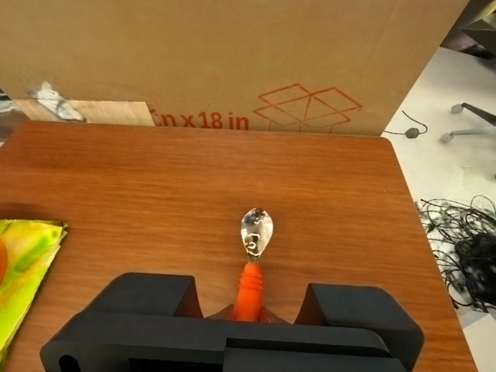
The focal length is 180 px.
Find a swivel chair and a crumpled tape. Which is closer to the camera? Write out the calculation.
Swivel chair: pixel (450, 137), depth ≈ 119.1 cm
Crumpled tape: pixel (64, 113), depth ≈ 29.0 cm
Depths: 29.0 < 119.1
Answer: crumpled tape
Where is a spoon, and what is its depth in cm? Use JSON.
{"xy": [256, 239], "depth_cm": 15.4}
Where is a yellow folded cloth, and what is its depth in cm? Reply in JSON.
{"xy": [20, 235], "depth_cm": 19.1}
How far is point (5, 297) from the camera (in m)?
0.169
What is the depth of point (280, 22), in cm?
19.6
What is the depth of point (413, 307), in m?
0.176
